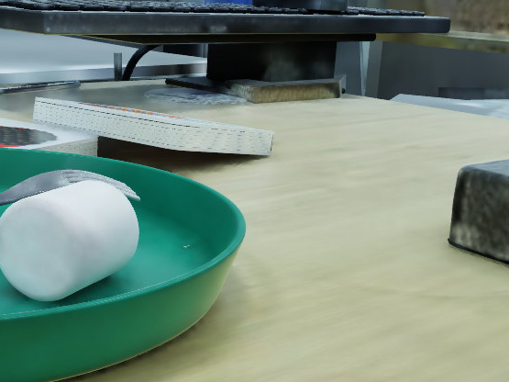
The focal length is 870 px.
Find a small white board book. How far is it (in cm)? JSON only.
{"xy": [190, 140], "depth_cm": 40.9}
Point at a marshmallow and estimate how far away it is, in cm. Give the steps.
Pixel: (86, 223)
Endpoints: (50, 190), (83, 287)
Apparent size = √((83 − 50)² + (287 − 190)²) = 102 px
Real size ≈ 2.8 cm
Distance = focal length × real size / apparent size = 870 × 2.8 / 102 = 23.9 cm
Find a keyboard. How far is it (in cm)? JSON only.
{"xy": [253, 19], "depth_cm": 64.2}
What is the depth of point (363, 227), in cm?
33.9
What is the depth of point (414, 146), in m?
0.52
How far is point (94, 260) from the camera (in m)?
0.23
